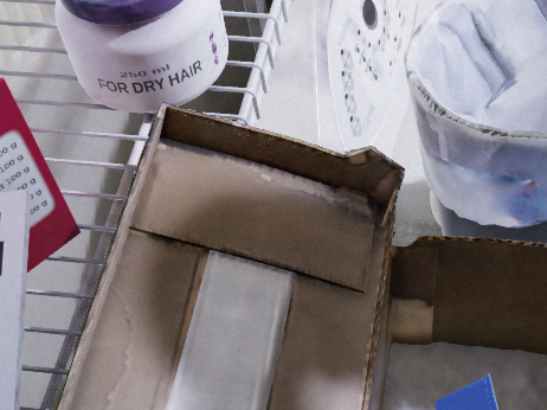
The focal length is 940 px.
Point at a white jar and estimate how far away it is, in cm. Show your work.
Position in the image: (173, 75)
Endpoints: (68, 55), (227, 55)
Size in the image = 227 - 68 = 159 px
Physical size ≈ 10.1 cm
Distance = focal length · physical size / size in the image = 940 · 10.1 / 159 = 59.7 cm
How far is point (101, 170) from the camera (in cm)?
115.6
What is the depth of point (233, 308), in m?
0.544
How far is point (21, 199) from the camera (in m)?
0.479
